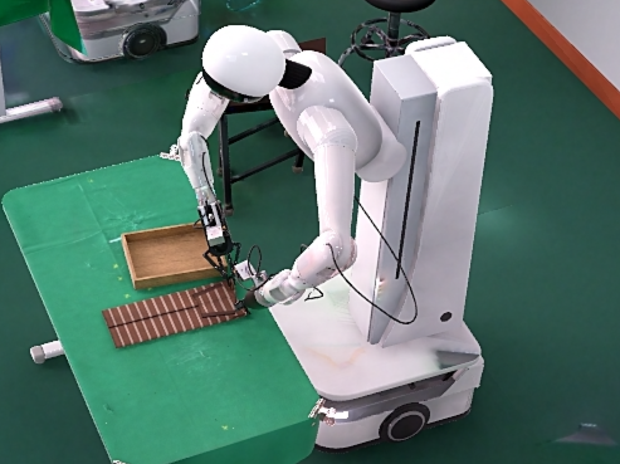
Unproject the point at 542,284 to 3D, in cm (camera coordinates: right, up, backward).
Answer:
(86.1, -19.5, -524.4)

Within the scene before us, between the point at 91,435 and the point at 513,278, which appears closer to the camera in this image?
the point at 91,435

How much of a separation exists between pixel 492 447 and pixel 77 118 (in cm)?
225.8

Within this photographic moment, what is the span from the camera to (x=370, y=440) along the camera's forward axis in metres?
4.61

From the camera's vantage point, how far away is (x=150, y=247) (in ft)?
14.12

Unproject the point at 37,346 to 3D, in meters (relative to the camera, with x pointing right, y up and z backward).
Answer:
(-0.929, -0.389, -4.820)

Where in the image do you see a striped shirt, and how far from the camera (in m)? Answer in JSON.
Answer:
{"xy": [175, 316], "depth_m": 4.092}

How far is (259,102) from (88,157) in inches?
30.60

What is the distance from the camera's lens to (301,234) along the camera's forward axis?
537.2 cm

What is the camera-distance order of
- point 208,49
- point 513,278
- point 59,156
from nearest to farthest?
1. point 208,49
2. point 513,278
3. point 59,156

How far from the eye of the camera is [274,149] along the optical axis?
18.821 feet

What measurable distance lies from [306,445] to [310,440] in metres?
0.02

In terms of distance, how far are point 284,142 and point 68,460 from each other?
1.78 m

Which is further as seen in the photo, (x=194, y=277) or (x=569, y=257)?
(x=569, y=257)

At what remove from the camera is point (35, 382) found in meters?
4.76

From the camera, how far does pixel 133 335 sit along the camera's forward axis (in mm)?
4029

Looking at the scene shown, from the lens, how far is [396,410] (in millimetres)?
4547

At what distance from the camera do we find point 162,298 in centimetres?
414.1
